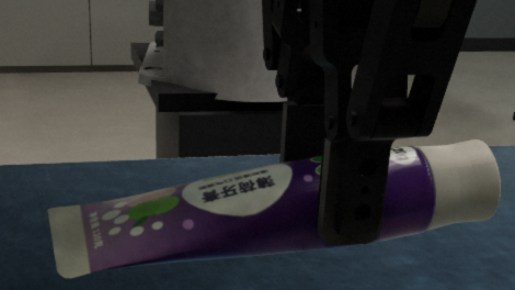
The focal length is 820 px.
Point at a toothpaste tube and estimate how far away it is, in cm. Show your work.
Location: (255, 197)
Edge pixels: (52, 244), (317, 203)
Span in the image = sqrt((317 - 52)^2 + (244 - 203)^2) = 268 px
True span: about 9.1 cm
Distance from the camera = focal length * true span / span in the image = 820 * 9.1 / 268 = 27.8 cm
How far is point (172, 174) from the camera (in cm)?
52.7
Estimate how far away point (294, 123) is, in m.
0.31
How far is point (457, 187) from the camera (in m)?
0.30
